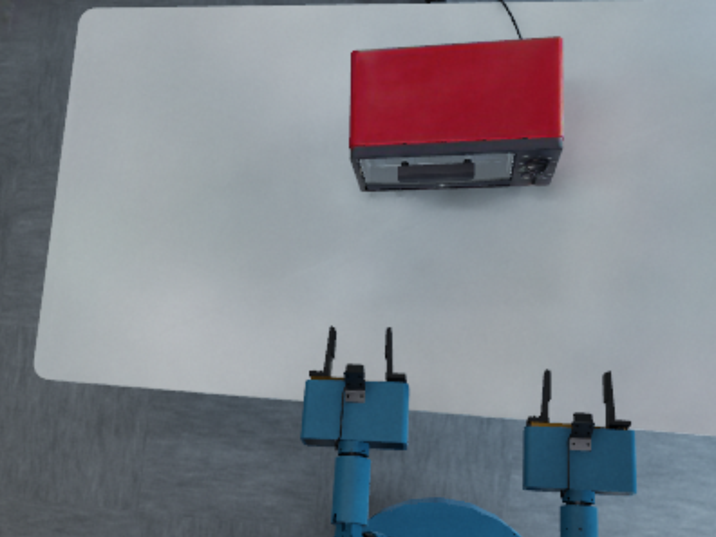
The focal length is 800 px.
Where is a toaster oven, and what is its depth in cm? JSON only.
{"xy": [420, 136], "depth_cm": 126.6}
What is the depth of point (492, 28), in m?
1.47
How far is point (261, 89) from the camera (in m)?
1.54
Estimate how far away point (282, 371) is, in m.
1.47
